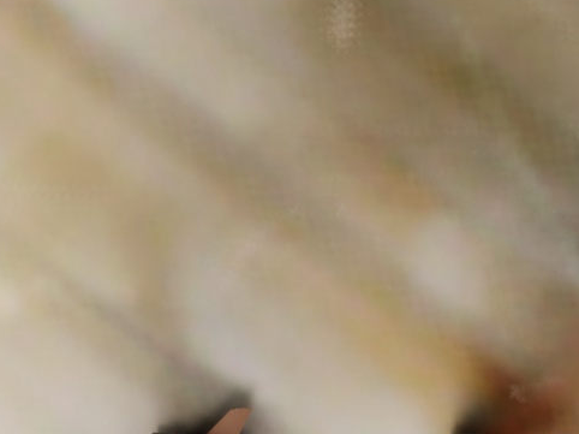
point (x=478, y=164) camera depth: 16.9 cm
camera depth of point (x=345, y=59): 16.9 cm
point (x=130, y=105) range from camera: 17.0 cm
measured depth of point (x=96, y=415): 17.2 cm
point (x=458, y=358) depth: 17.0 cm
